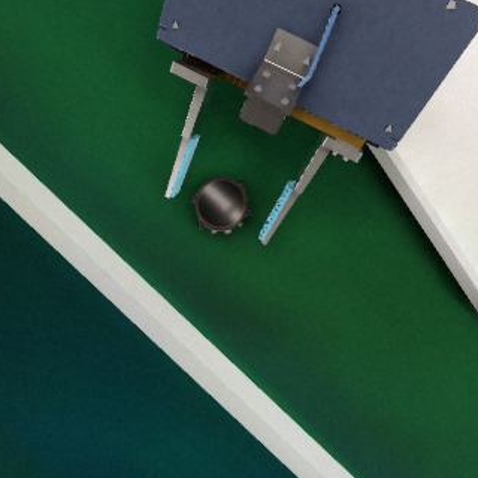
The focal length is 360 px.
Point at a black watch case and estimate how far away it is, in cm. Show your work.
Position in the image: (226, 208)
Endpoints: (214, 177), (228, 232)
Size in the image = √((228 - 214)² + (232 - 177)²) = 57 px
Physical size ≈ 4.7 cm
Depth = focal length · physical size / size in the image = 360 · 4.7 / 57 = 29.7 cm
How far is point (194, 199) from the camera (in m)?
0.310
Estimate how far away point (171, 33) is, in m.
0.218
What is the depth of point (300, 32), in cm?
20.1
